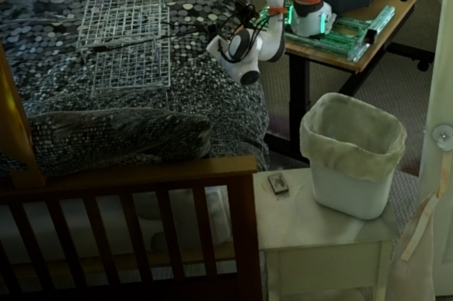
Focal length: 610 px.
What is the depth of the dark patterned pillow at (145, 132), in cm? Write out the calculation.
True size ≈ 45.7 cm
Edges: (32, 146), (211, 125)
Size in the image = √((211 - 32)² + (146 - 125)²) = 180 px
Distance = focal length × true size / size in the image = 610 × 45.7 / 180 = 154.9 cm
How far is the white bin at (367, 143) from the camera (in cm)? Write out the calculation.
True size ≈ 33.0 cm
Edges: (328, 206), (364, 102)
Size in the image = √((364 - 328)² + (206 - 102)²) = 110 px
Distance = focal length × true size / size in the image = 610 × 33.0 / 110 = 183.0 cm
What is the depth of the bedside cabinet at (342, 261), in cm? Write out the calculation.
True size ≈ 36.6 cm
Edges: (264, 270), (389, 257)
Size in the image = √((389 - 264)² + (270 - 257)²) = 126 px
Distance = focal length × true size / size in the image = 610 × 36.6 / 126 = 177.2 cm
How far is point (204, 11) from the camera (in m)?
2.673
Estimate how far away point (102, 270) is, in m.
1.880
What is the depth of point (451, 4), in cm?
161.9
